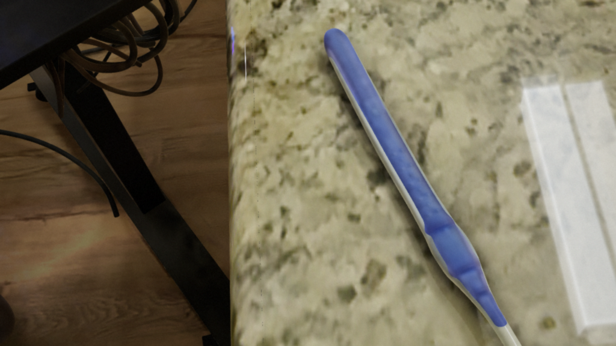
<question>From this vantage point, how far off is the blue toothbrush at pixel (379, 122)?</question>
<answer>About 27.2 centimeters.</answer>
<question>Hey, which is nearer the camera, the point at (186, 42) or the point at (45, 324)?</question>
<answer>The point at (45, 324).</answer>
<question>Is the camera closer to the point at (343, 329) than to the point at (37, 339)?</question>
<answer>Yes.</answer>
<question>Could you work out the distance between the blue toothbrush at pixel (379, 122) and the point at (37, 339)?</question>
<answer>About 101.3 centimeters.</answer>
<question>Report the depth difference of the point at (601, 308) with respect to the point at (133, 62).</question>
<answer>About -38.2 centimeters.</answer>
